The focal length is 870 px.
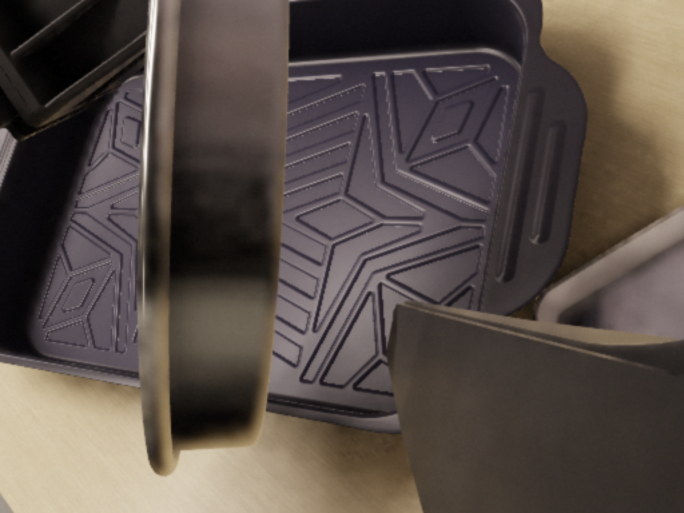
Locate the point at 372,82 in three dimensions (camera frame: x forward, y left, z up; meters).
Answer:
(0.604, -0.019, 0.119)

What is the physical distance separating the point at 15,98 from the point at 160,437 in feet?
0.64

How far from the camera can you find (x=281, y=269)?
57.6 cm

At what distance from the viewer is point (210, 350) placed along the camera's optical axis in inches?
5.24

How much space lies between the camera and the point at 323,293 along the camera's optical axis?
55.6 cm

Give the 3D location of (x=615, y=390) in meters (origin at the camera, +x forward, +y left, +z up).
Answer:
(0.068, -0.020, -0.010)

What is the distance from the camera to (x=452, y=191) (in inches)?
21.50

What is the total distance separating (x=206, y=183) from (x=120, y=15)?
7.48 inches

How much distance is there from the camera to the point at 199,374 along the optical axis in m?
0.14

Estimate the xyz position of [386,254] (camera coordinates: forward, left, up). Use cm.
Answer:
(54.9, -2.6, 0.1)

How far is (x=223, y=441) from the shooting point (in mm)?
157

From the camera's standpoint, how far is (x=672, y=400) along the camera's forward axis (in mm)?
60

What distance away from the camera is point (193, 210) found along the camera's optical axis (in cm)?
12.3

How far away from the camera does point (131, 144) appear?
678mm

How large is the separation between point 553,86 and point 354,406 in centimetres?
20.9
